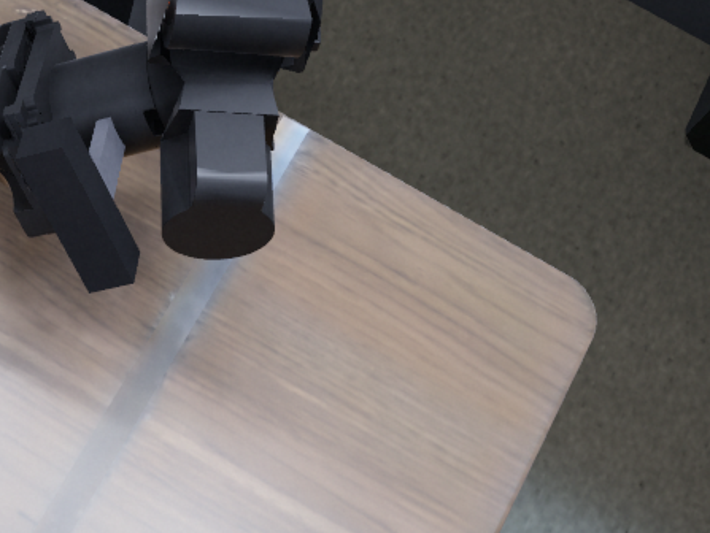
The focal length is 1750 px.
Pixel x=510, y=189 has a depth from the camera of 2.1 m.
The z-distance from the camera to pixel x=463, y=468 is 1.0 m.
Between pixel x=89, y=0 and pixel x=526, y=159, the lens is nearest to pixel x=89, y=0.
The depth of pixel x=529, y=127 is 2.2 m.
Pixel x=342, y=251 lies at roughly 1.1 m from the camera.
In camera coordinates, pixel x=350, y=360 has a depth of 1.0 m.
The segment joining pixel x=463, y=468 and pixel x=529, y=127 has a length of 1.2 m.
